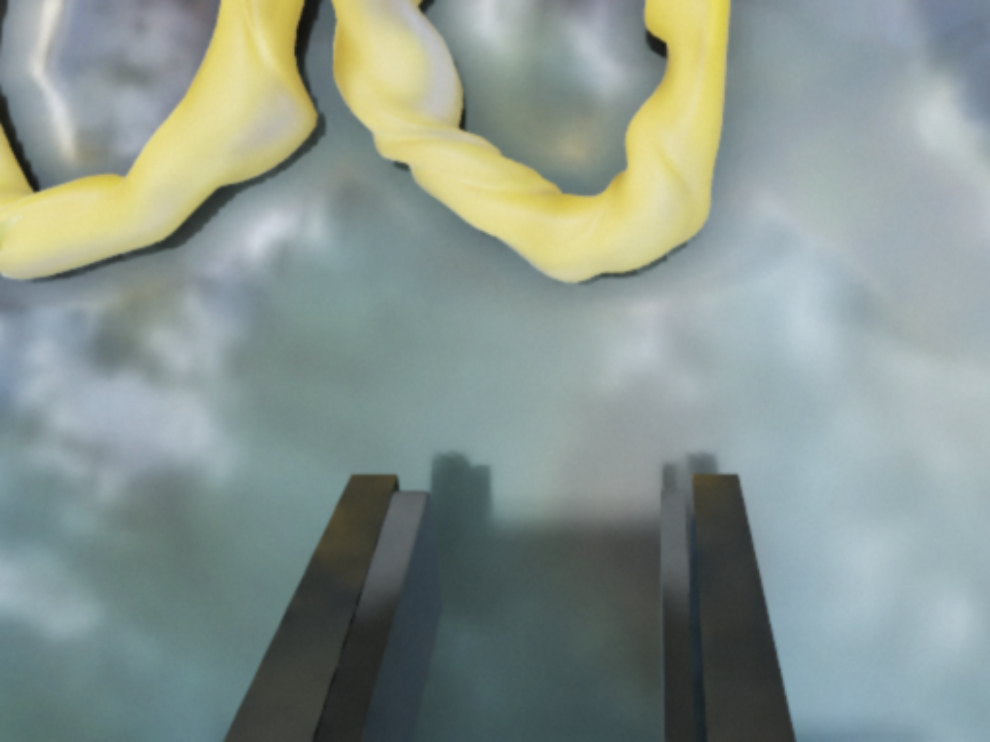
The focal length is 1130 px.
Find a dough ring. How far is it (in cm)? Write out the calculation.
Position in the image: (421, 78)
Edge pixels: (335, 36), (726, 70)
Size in the image = sqrt((726 - 335)^2 + (70 - 36)^2) = 392 px
Actual size ≈ 4.8 cm
Distance = focal length * actual size / size in the image = 1130 * 4.8 / 392 = 13.8 cm
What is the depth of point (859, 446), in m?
0.140
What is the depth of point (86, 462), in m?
0.142
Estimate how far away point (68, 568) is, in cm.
14.0
